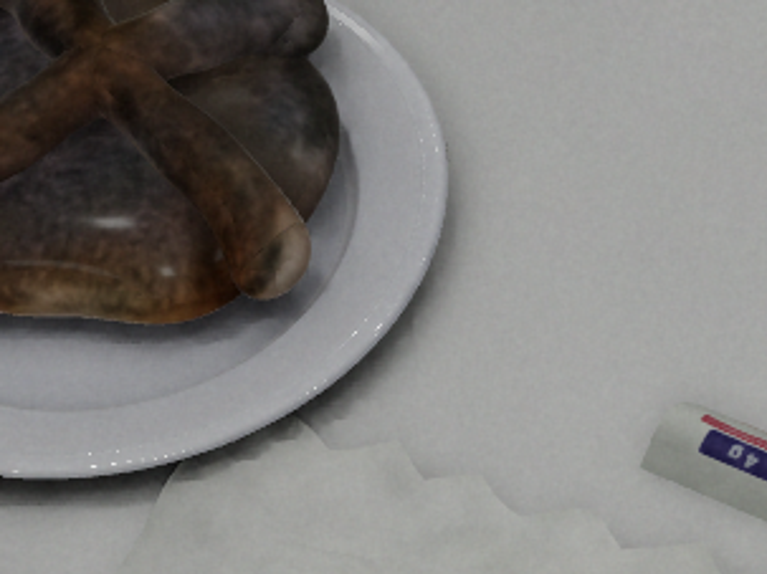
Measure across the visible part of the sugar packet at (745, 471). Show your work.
Actual size ≈ 2.1 cm
Opposite edges: (731, 505), (763, 430)
Apparent size = √((763 − 731)² + (505 − 430)²) = 82 px
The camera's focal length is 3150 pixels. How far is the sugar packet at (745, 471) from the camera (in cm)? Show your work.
Distance = focal length × actual size ÷ apparent size = 3150 × 2.1 ÷ 82 = 80.7 cm
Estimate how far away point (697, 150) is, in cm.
88.1
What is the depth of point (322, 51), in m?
0.89
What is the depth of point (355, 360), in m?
0.82
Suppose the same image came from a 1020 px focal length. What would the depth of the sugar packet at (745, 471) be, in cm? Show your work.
Distance = focal length × actual size ÷ apparent size = 1020 × 2.1 ÷ 82 = 26.1 cm
